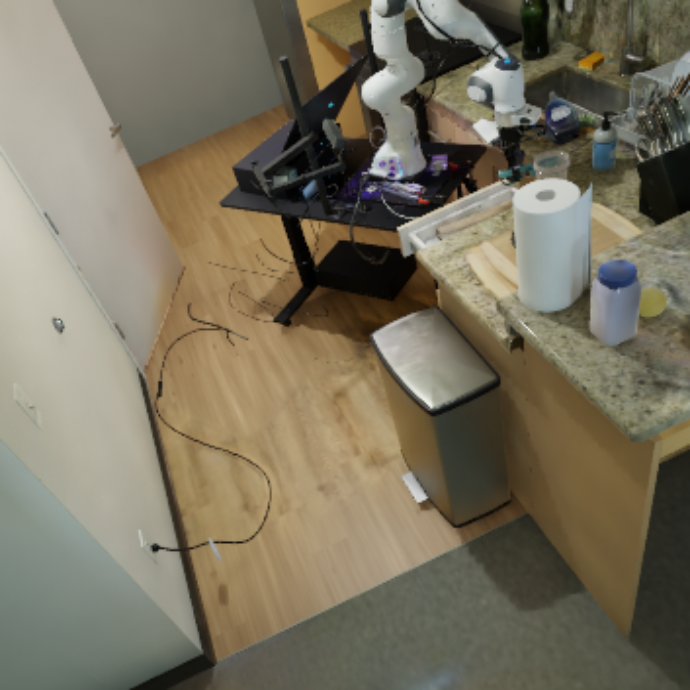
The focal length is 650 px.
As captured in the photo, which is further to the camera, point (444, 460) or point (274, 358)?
point (274, 358)

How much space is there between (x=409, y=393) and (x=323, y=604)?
82.9 centimetres

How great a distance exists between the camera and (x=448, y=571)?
2187 mm

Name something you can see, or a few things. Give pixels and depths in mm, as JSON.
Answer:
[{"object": "paper towel roll", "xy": [563, 245], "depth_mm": 1454}, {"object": "trash can", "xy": [440, 450], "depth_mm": 1998}]

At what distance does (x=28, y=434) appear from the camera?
1.444m

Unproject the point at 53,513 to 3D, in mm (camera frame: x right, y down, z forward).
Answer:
(-683, 395, 1460)

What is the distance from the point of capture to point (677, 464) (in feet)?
7.546

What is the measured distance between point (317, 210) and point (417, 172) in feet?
1.365

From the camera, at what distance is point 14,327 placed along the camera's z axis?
1.683 metres

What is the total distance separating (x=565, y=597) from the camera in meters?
2.049

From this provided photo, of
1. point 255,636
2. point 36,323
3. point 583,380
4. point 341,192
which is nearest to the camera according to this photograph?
point 583,380

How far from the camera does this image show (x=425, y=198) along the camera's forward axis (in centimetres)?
245.5

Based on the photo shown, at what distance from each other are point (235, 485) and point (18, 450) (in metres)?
1.365

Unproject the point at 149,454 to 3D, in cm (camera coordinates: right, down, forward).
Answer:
(-80.3, 45.0, 259.2)

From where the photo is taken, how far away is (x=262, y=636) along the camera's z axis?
215.4 centimetres

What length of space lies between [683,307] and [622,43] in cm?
156.8

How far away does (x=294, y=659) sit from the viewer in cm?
207.5

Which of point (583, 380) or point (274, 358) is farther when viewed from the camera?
point (274, 358)
